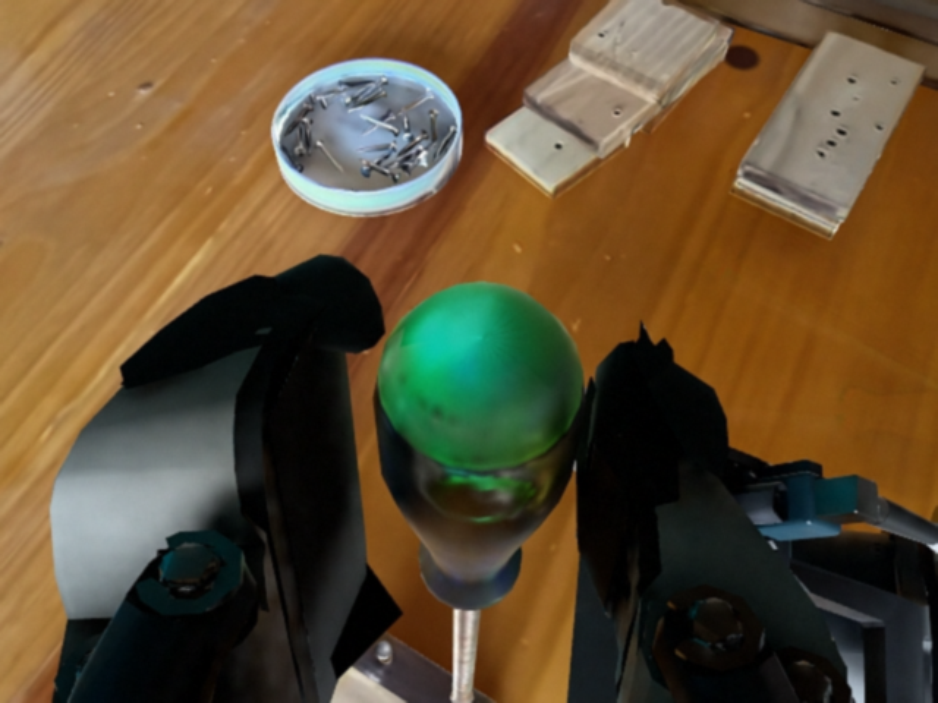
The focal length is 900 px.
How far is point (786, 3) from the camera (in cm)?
48.7
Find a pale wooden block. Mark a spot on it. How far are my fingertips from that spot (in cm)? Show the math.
Where the fingertips would meet: pixel (478, 380), depth ≈ 13.1 cm
Pale wooden block: pixel (824, 169), depth ≈ 39.0 cm
Ahead = object depth − fingertip depth = 39.0 − 13.1 = 25.9 cm
Right of the fingertips ≈ 15.2 cm
Down from the fingertips ≈ -8.3 cm
Distance = √(ahead² + right² + down²) = √(25.9² + 15.2² + (-8.3)²) = 31.2 cm
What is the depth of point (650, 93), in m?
0.425
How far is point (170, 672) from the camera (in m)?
0.068
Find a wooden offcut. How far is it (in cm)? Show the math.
Location: (531, 134)
Opposite edges: (483, 135), (594, 170)
Size in pixels = √((594 − 483)² + (170 − 135)²) = 116 px
Actual size ≈ 5.5 cm
Depth = focal length × actual size / size in pixels = 900 × 5.5 / 116 = 42.7 cm
